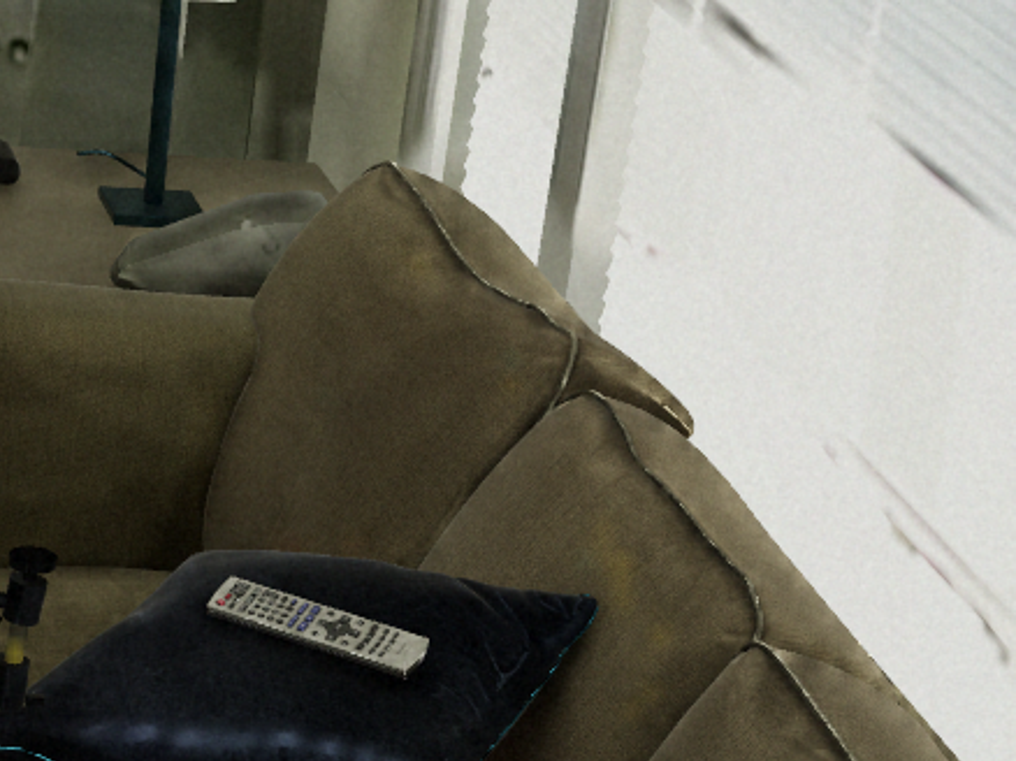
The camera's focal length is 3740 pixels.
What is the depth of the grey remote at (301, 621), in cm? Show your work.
Physical size ≈ 19.4 cm
Edges: (216, 593), (421, 661)
Size in the image = √((421 - 216)² + (661 - 593)²) = 216 px
Distance from the camera = focal length · physical size / size in the image = 3740 · 19.4 / 216 = 335.9 cm
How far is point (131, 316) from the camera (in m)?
4.131
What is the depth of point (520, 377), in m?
3.700
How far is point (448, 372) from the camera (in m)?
3.779
